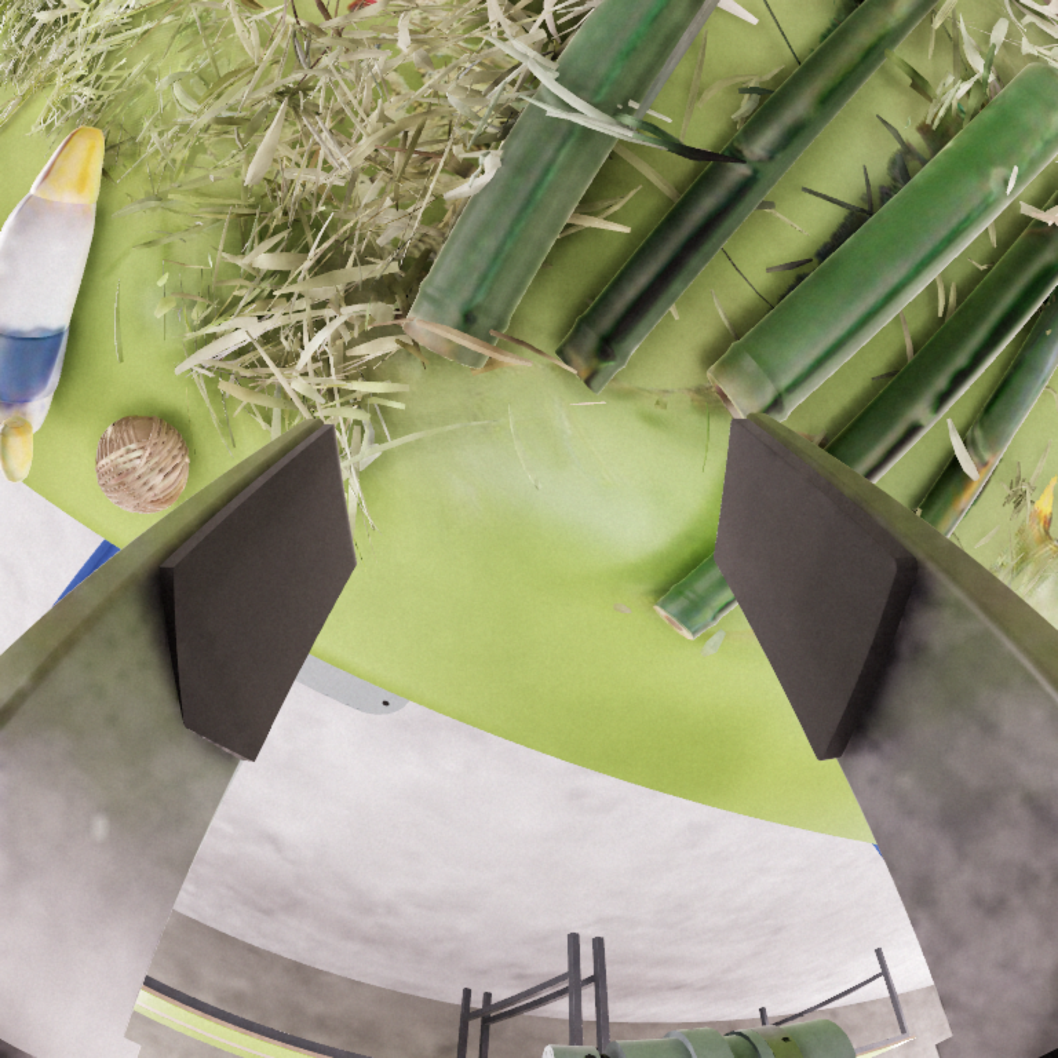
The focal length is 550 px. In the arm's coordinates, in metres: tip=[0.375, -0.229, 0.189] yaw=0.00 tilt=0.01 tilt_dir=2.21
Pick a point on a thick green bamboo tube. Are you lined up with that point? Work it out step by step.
Thick green bamboo tube: pixel (970, 175)
Going straight down, the gripper lands at: (538, 378)
Error right in the picture ≈ 0.164 m
Error up in the picture ≈ 0.098 m
Picture right, in the arm's axes = (cos(yaw), sin(yaw)) = (cos(0.00), sin(0.00)) = (1.000, 0.000)
Picture up, in the arm's axes = (-sin(yaw), cos(yaw)) = (0.000, 1.000)
Move = error right × picture right + error up × picture up = 0.164 × (1.000, 0.000) + 0.098 × (0.000, 1.000) = (0.164, 0.098) m
Goal = tip + move = (0.375, -0.229) + (0.164, 0.098) = (0.539, -0.131) m
Length of the move = √(0.164² + 0.098²) = 0.191 m
Lined up (within 0.02 m)? 0.191 ≥ 0.02, so no
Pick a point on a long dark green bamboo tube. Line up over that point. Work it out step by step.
Long dark green bamboo tube: pixel (955, 345)
Going straight down, the gripper lands at: (538, 378)
Error right in the picture ≈ 0.171 m
Error up in the picture ≈ 0.028 m
Picture right, in the arm's axes = (cos(yaw), sin(yaw)) = (cos(0.00), sin(0.00)) = (1.000, 0.000)
Picture up, in the arm's axes = (-sin(yaw), cos(yaw)) = (0.000, 1.000)
Move = error right × picture right + error up × picture up = 0.171 × (1.000, 0.000) + 0.028 × (0.000, 1.000) = (0.171, 0.028) m
Goal = tip + move = (0.375, -0.229) + (0.171, 0.028) = (0.546, -0.201) m
Length of the move = √(0.171² + 0.028²) = 0.173 m
Lined up before the move (within 0.02 m)? 0.173 ≥ 0.02, so no
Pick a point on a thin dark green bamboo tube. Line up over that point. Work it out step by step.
Thin dark green bamboo tube: pixel (672, 270)
Going straight down, the gripper lands at: (538, 378)
Error right in the picture ≈ 0.046 m
Error up in the picture ≈ 0.042 m
Picture right, in the arm's axes = (cos(yaw), sin(yaw)) = (cos(0.00), sin(0.00)) = (1.000, 0.000)
Picture up, in the arm's axes = (-sin(yaw), cos(yaw)) = (0.000, 1.000)
Move = error right × picture right + error up × picture up = 0.046 × (1.000, 0.000) + 0.042 × (0.000, 1.000) = (0.046, 0.042) m
Goal = tip + move = (0.375, -0.229) + (0.046, 0.042) = (0.421, -0.187) m
Length of the move = √(0.046² + 0.042²) = 0.062 m
Lined up before the move (within 0.02 m)? 0.062 ≥ 0.02, so no
